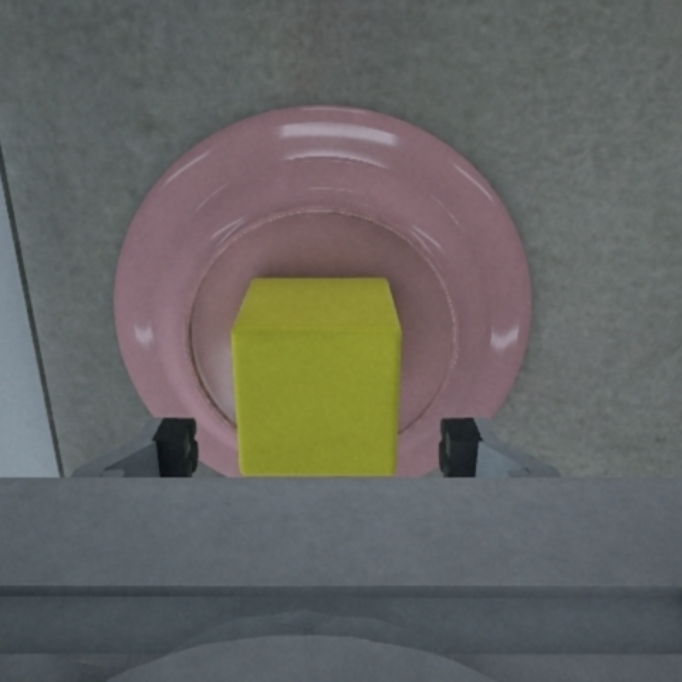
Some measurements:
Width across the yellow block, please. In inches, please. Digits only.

2.3

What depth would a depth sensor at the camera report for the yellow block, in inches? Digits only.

8.9

